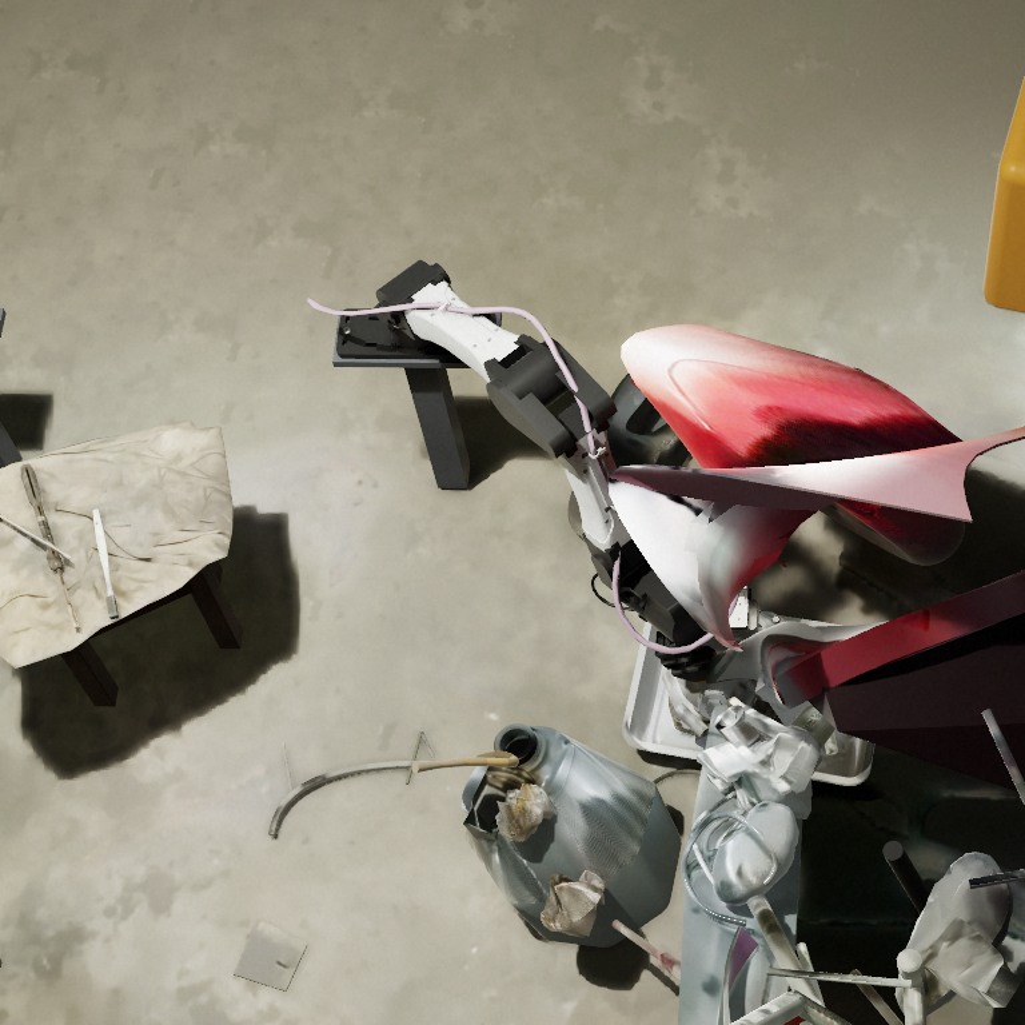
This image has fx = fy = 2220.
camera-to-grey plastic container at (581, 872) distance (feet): 8.9
